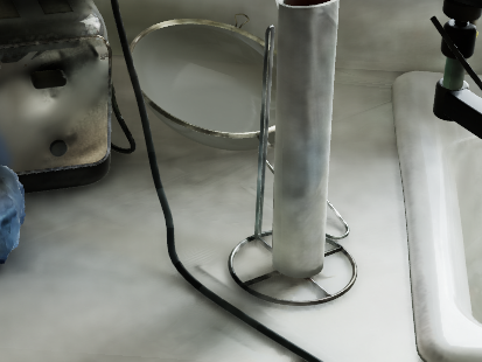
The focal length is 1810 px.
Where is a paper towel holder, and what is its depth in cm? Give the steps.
Pixel: (307, 8)
Opposite edges: (275, 132), (330, 134)
Apparent size = sqrt((330 - 275)^2 + (134 - 132)^2) = 55 px
Physical size ≈ 5.1 cm
Depth = focal length * physical size / apparent size = 1810 * 5.1 / 55 = 167.8 cm
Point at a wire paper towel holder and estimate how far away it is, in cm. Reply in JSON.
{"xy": [266, 78], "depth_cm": 170.7}
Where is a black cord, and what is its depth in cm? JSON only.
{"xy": [193, 282], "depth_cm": 172.3}
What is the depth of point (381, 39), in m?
2.12
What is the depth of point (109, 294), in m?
1.71
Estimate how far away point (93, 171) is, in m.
1.87
